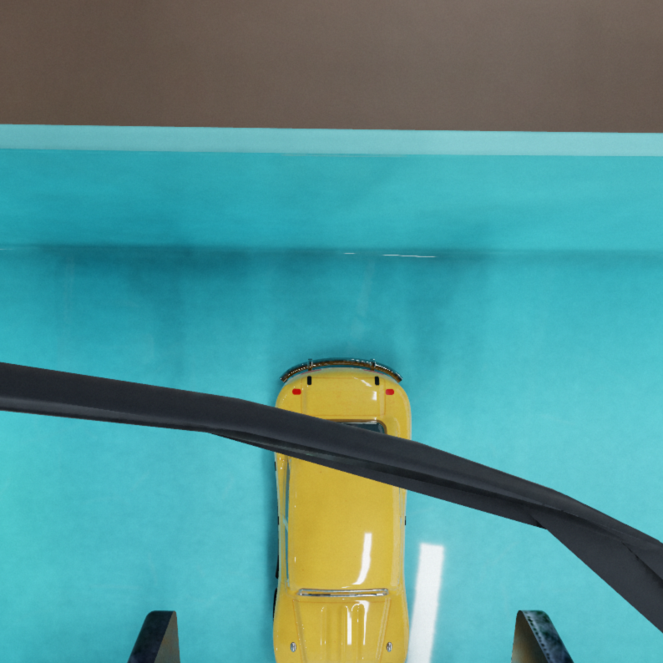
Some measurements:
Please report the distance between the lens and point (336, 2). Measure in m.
0.207

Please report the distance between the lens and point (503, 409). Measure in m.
0.209

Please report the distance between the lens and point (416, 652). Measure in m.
0.211

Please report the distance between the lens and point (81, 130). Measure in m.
0.106

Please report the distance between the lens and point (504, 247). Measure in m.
0.200

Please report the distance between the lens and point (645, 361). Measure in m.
0.209

